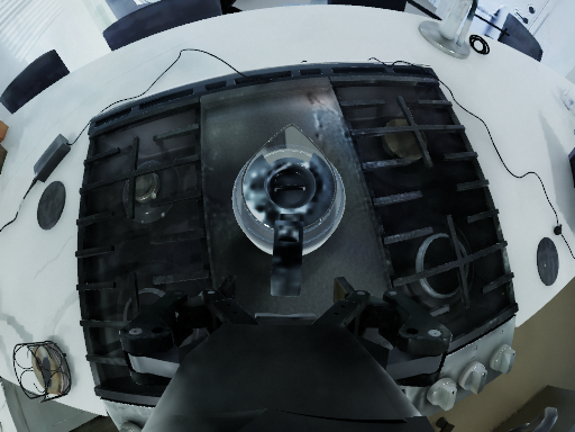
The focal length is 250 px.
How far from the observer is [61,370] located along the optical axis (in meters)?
0.25

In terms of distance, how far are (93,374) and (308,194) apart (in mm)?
448

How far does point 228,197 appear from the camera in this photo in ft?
1.11

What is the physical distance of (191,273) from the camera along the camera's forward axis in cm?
30.5

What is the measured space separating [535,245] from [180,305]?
2.063 ft

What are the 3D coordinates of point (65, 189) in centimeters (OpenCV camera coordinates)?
(-47.0, -5.6, 37.4)

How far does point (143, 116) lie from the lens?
0.38m

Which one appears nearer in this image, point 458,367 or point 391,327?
point 391,327

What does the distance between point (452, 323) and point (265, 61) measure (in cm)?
61.3

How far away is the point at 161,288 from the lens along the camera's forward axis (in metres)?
0.34

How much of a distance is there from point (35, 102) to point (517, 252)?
4.668ft

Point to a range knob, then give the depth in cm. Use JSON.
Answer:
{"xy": [476, 371], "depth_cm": 25.8}

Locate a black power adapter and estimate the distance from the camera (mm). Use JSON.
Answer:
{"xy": [49, 159], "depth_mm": 363}

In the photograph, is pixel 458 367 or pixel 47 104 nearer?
pixel 458 367

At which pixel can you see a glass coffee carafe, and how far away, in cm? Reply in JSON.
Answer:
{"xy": [270, 209], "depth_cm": 23.1}

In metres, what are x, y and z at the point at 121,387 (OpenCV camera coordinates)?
(-0.277, 0.287, 0.278)

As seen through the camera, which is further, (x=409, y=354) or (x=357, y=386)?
(x=409, y=354)

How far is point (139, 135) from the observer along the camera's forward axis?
0.41 m

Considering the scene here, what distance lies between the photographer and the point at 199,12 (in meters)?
0.62

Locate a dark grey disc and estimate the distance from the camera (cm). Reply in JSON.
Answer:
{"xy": [550, 259], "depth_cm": 32.1}

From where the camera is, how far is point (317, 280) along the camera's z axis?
0.31 meters
